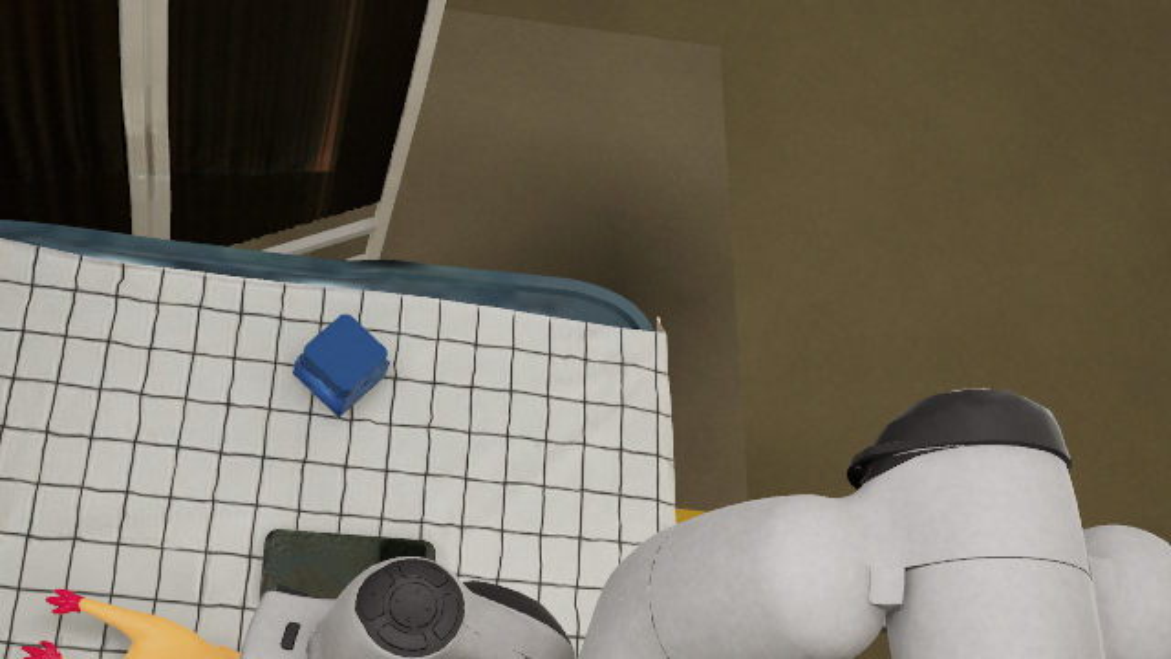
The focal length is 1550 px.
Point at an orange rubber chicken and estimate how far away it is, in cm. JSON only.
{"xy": [145, 636], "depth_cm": 127.1}
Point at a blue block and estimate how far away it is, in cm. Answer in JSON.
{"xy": [335, 378], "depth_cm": 141.6}
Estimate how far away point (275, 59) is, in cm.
171.9
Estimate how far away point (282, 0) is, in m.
1.626
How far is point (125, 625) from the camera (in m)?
1.268
